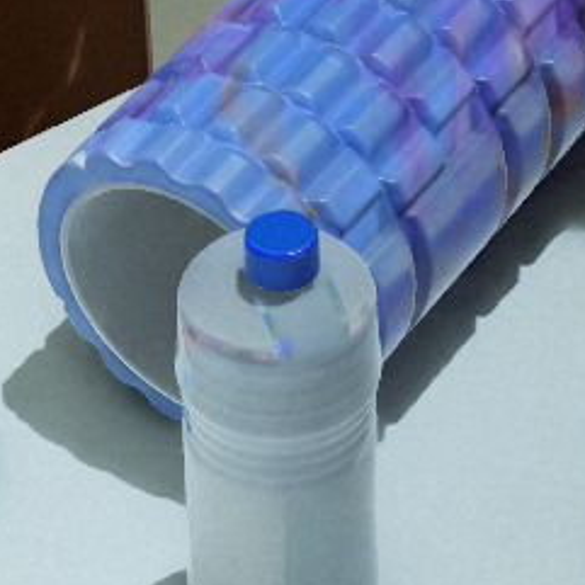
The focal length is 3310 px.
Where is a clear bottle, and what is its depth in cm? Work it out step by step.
Pixel: (273, 382)
Endpoints: (184, 446), (376, 446)
Span in the image = 376 - 184 = 192 px
True span ≈ 6.4 cm
Depth = focal length × true span / span in the image = 3310 × 6.4 / 192 = 110.3 cm
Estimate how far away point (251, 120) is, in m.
1.164
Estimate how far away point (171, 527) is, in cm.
121.1
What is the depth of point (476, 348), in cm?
126.8
